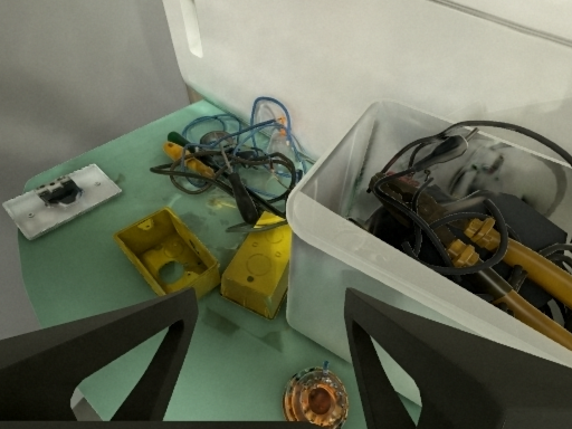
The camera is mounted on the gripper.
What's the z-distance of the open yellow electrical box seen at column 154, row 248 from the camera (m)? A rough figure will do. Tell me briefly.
Somewhere near 0.32 m.
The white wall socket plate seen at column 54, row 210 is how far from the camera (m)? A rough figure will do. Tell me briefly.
0.34 m.
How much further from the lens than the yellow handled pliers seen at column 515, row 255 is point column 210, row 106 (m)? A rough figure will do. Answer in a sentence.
Point column 210, row 106 is farther by 0.35 m.
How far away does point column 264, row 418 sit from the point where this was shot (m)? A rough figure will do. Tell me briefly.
About 0.21 m.
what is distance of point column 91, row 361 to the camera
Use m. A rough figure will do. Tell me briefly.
0.05 m.
